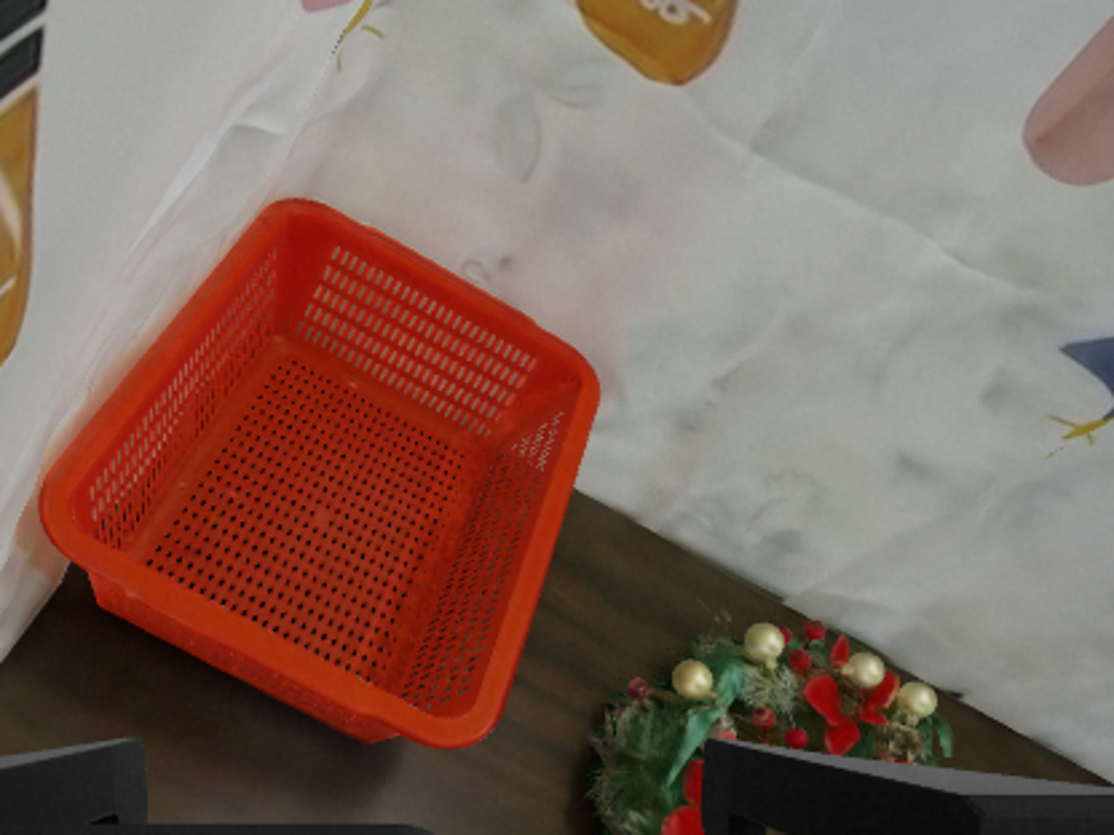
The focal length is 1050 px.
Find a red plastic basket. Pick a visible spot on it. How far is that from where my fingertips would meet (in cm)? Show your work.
Where the fingertips would meet: at (423, 777), depth ≈ 16.8 cm
Red plastic basket: at (376, 713), depth ≈ 51.1 cm
Forward = object depth − fingertip depth = 51.1 − 16.8 = 34.3 cm
Right of the fingertips ≈ -2.5 cm
Down from the fingertips ≈ 6.0 cm
Distance = √(forward² + right² + down²) = √(34.3² + (-2.5)² + 6.0²) = 34.9 cm
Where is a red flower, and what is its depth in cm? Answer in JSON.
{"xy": [842, 739], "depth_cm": 68.1}
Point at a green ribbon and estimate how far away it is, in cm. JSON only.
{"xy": [697, 729], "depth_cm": 64.5}
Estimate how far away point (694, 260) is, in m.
0.653
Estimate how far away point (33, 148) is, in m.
0.247
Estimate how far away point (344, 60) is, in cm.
60.7
